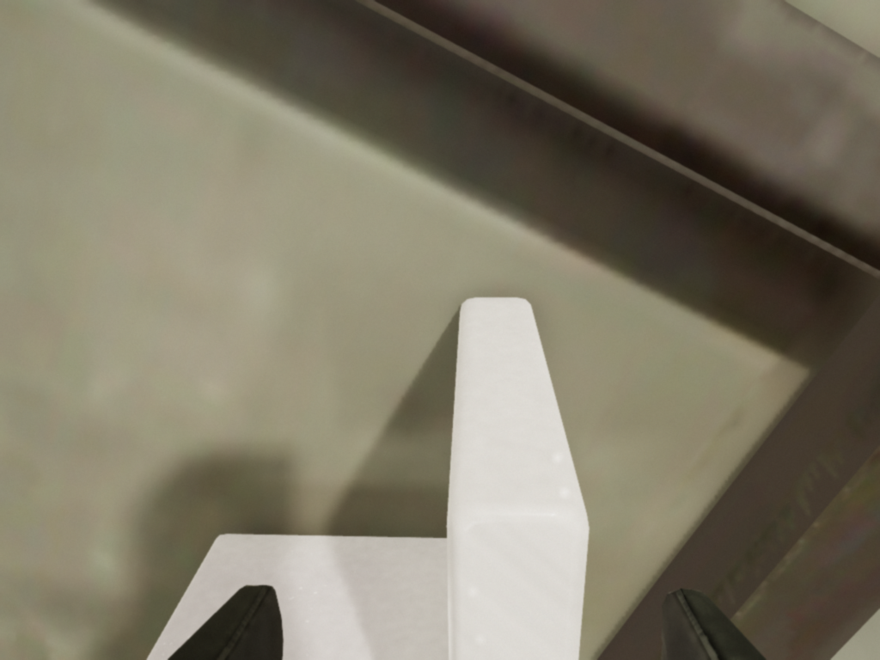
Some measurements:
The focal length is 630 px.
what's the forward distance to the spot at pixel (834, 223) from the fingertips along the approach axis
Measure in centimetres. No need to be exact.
5 cm
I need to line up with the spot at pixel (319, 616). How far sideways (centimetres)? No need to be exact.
left 4 cm
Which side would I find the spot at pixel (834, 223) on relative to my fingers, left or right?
right
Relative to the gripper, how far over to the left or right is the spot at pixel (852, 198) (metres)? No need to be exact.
right 0.07 m
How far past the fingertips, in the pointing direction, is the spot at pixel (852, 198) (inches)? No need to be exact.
2 in
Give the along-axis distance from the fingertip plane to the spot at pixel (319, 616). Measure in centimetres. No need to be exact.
4 cm
